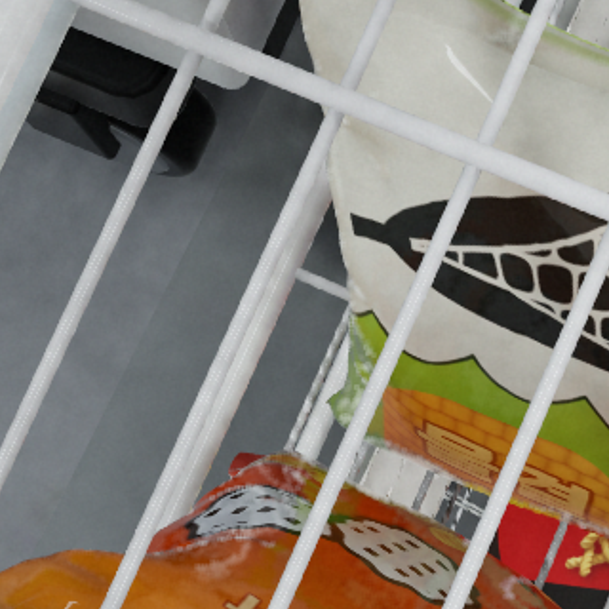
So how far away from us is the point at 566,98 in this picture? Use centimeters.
30.8 centimetres
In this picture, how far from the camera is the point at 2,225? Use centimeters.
119.7 centimetres
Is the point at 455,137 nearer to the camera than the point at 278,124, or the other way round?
the point at 455,137
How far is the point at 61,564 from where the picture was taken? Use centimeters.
31.1 centimetres
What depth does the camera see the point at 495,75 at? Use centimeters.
31.3 centimetres
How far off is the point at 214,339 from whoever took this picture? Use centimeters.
115.7 centimetres
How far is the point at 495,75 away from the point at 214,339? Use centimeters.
85.5 centimetres
